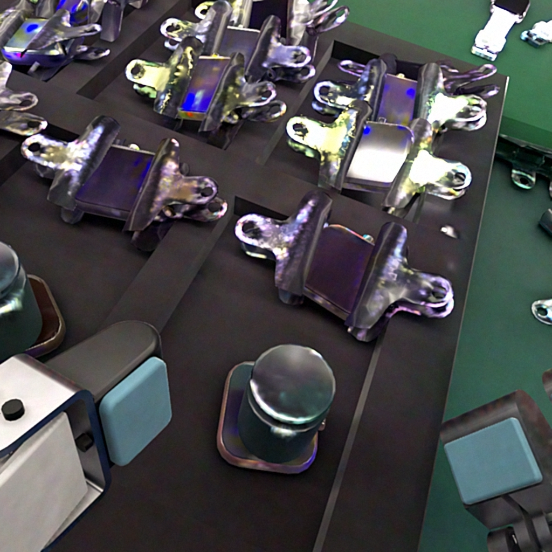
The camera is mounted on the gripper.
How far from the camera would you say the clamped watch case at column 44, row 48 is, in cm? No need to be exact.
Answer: 32
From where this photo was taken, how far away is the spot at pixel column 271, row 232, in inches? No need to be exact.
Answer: 10
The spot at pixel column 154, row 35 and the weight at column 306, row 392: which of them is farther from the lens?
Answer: spot at pixel column 154, row 35
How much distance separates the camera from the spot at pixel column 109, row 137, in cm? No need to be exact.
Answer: 27
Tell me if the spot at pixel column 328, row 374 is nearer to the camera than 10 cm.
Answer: no
